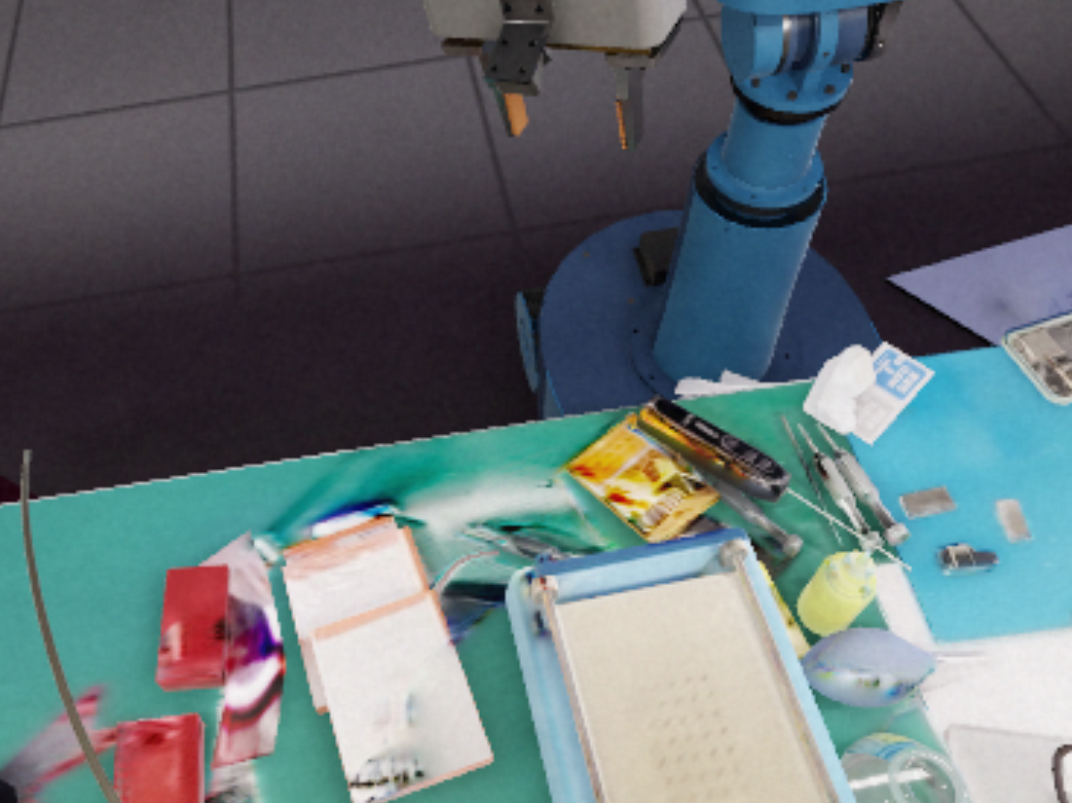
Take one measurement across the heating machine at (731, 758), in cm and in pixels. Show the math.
True size ≈ 16.7 cm
Endpoints: (552, 801), (829, 736)
Apparent size = √((829 − 552)² + (801 − 736)²) = 285 px
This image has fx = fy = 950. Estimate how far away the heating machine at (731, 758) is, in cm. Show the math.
Distance from the camera = focal length × true size / apparent size = 950 × 16.7 / 285 = 55.7 cm
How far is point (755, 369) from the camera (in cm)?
139.6
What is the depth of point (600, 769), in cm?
54.4
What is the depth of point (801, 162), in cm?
110.4
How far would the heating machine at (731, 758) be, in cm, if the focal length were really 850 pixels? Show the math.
Distance from the camera = focal length × true size / apparent size = 850 × 16.7 / 285 = 49.8 cm
